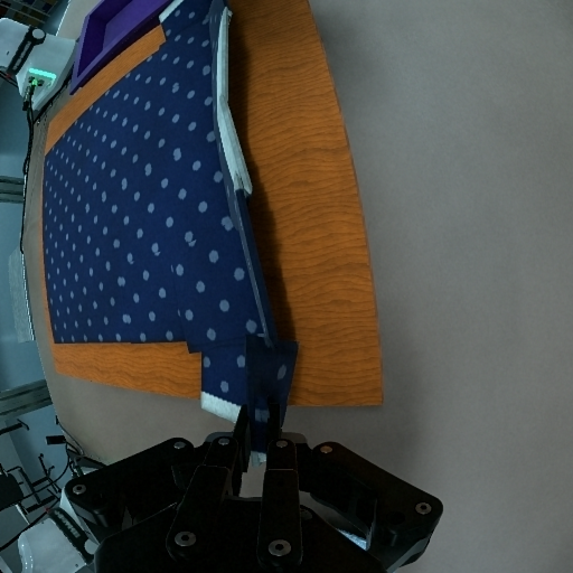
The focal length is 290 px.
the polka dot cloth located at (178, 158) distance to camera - 21.6 centimetres
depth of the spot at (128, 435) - 38.9 centimetres
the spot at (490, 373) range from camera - 20.5 centimetres
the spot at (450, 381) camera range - 21.9 centimetres
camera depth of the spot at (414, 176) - 22.0 centimetres
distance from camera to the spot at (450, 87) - 19.7 centimetres
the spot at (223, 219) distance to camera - 20.2 centimetres
